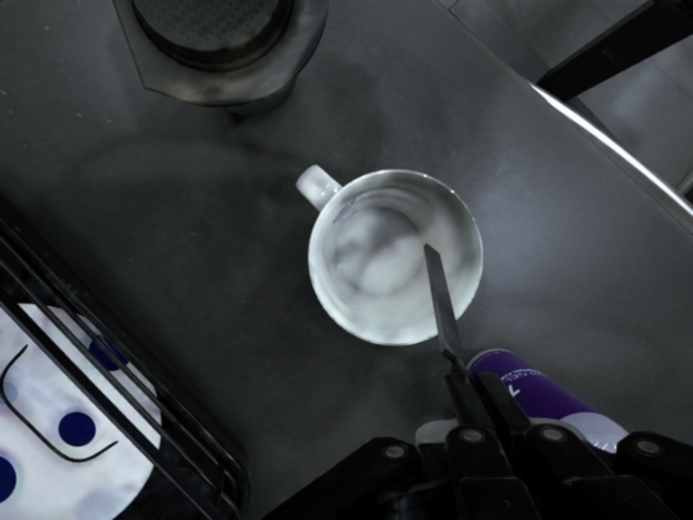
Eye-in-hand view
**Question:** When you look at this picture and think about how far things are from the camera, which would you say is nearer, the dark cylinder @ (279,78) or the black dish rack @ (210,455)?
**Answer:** The dark cylinder

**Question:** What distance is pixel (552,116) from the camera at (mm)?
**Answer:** ~363 mm

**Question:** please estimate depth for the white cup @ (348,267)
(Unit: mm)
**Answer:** ~353 mm

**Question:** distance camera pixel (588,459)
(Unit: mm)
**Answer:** ~106 mm

